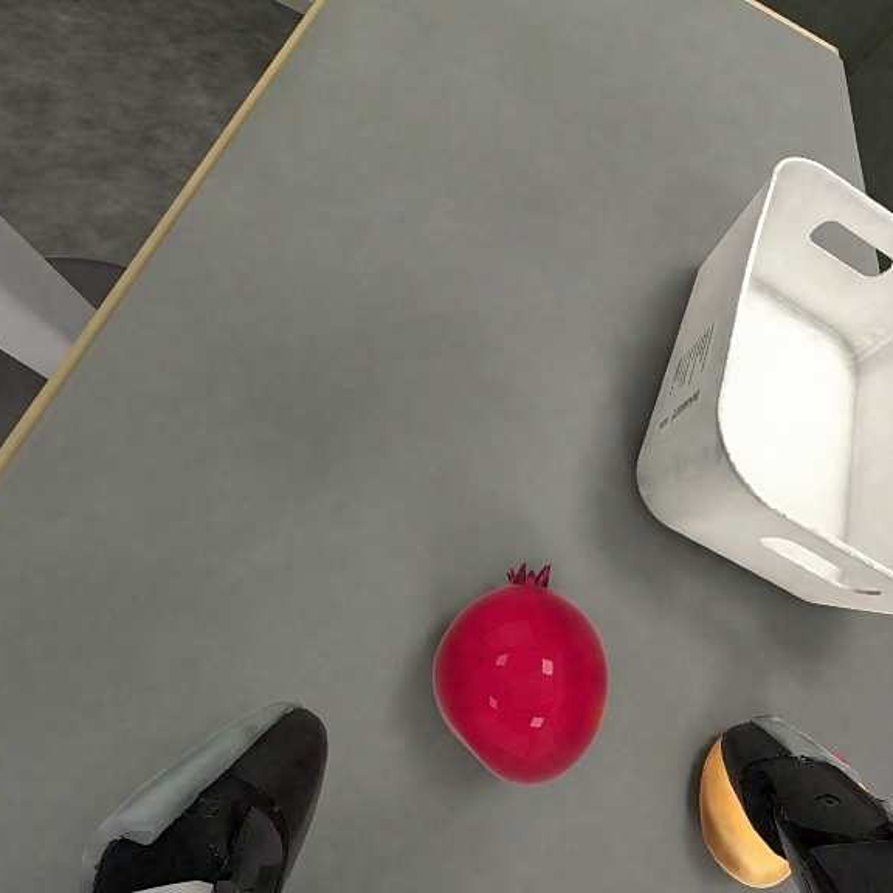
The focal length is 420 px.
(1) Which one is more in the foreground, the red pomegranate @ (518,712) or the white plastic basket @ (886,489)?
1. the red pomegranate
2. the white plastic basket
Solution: 1
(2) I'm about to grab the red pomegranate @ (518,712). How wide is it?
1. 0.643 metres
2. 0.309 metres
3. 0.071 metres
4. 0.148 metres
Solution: 3
